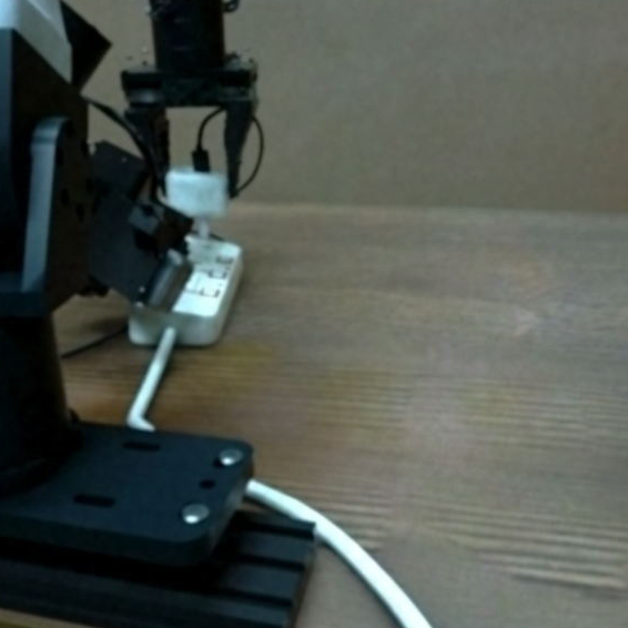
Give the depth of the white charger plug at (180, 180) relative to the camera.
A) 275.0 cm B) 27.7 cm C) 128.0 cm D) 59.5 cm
D
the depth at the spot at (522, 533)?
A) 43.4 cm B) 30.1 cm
B
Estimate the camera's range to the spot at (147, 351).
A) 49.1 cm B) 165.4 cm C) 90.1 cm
A
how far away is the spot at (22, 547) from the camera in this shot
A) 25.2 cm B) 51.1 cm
A
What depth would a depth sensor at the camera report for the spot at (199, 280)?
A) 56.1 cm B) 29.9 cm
A
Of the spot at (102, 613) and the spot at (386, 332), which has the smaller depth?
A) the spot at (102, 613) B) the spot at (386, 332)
A
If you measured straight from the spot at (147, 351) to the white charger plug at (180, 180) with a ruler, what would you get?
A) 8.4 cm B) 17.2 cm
B
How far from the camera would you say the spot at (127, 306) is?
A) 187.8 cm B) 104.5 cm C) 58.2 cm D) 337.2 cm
C
